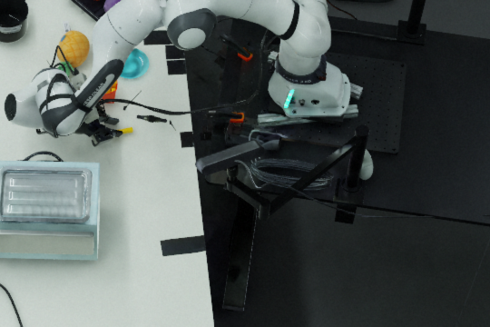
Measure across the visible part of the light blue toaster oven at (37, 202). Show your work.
Real size ≈ 26.6 cm
Edges: (37, 151), (37, 258)
Size in pixels = 258 − 151 = 107 px
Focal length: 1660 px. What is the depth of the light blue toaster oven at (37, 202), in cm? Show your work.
Depth = focal length × real size / size in pixels = 1660 × 26.6 / 107 = 412.7 cm
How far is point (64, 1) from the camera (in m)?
4.64
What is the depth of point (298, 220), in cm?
523.9
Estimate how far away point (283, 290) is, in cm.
509.9
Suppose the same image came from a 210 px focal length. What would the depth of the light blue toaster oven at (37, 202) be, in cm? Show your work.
Depth = focal length × real size / size in pixels = 210 × 26.6 / 107 = 52.2 cm
